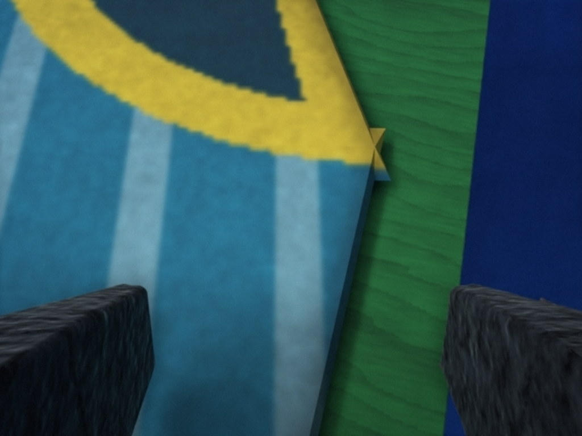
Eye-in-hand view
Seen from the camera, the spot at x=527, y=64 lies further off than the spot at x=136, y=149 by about 0.155m.
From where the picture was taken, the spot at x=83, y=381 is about 0.068m away.
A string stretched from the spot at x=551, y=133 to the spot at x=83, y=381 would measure 0.229m.
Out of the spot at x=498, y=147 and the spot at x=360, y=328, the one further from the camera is the spot at x=498, y=147.
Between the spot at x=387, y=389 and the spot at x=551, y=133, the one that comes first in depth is the spot at x=387, y=389.
